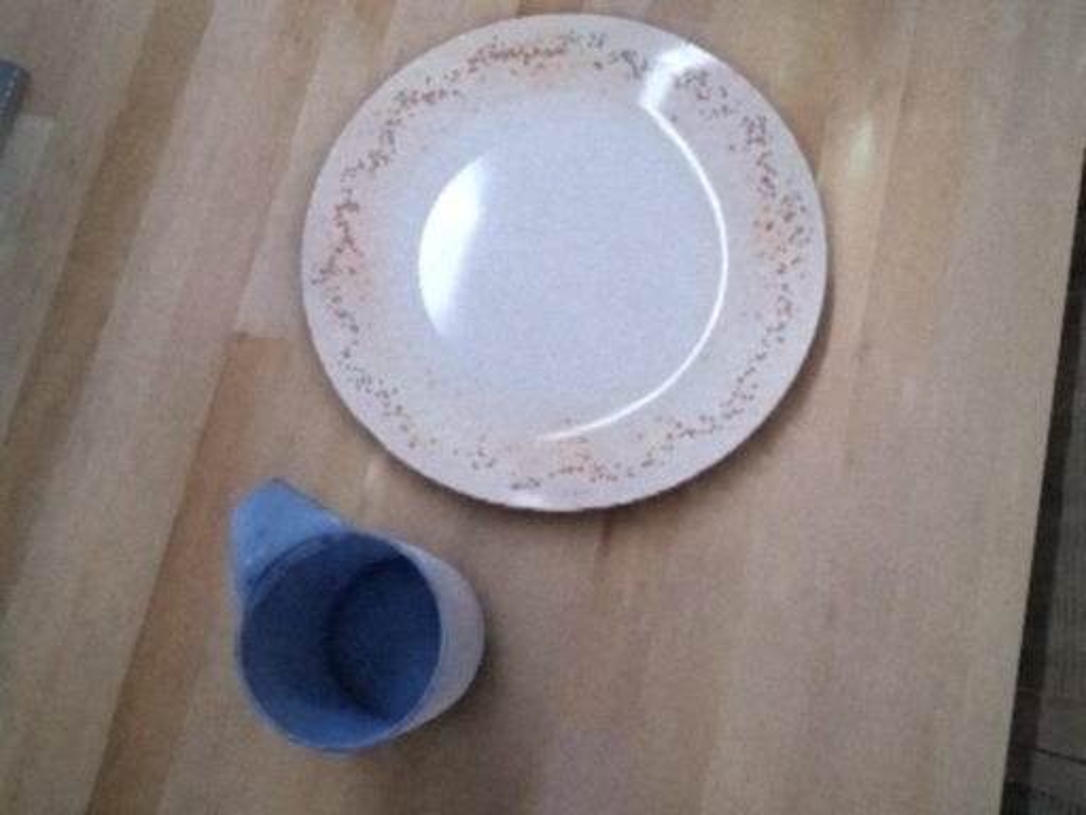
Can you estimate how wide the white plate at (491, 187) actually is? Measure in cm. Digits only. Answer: 25.4
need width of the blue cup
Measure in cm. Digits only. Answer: 10.3
